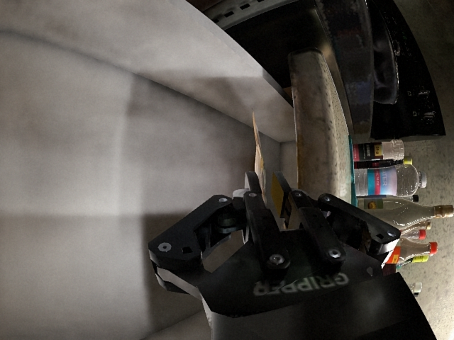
What's the left-right and up-down distance between where the gripper is pointing and the clear plastic bottle at [390, 180]?
[A] left: 37.4 cm, then up: 10.3 cm
[B] right: 37.4 cm, then up: 10.3 cm
[C] left: 37.4 cm, then down: 10.3 cm
[D] right: 37.4 cm, then down: 10.3 cm
-> [D]
Does the end effector have to travel left to line up with the seasoning bottle at [364, 149]?
[A] No
[B] Yes
-> [A]
How much reach is still needed along the approach axis to get level with the seasoning bottle at [364, 149]?
[A] 24.3 cm
[B] 42.5 cm
[C] 130.4 cm
[D] 74.4 cm
-> [A]
distance from camera to the clear plastic bottle at [390, 180]?
[A] 9.1 cm
[B] 19.0 cm
[C] 4.3 cm
[D] 39.9 cm
-> [D]
